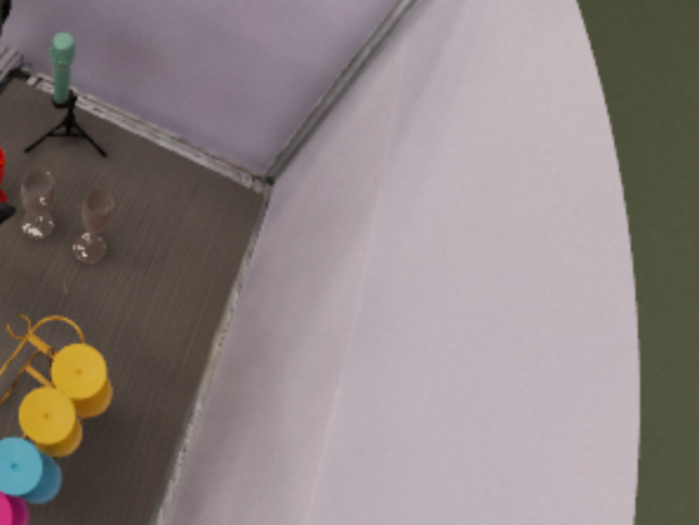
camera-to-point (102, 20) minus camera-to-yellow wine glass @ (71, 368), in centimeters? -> Just about 37.4 centimeters.
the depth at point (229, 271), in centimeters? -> Looks like 118.6 centimeters.
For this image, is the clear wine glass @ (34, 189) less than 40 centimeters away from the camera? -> No
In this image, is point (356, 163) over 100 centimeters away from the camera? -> No
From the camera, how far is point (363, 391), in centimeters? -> Roughly 51.0 centimeters from the viewpoint.
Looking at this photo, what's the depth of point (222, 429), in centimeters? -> It's 86.9 centimeters away.
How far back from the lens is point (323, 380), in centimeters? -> Point (323, 380) sits about 60.3 centimeters away.
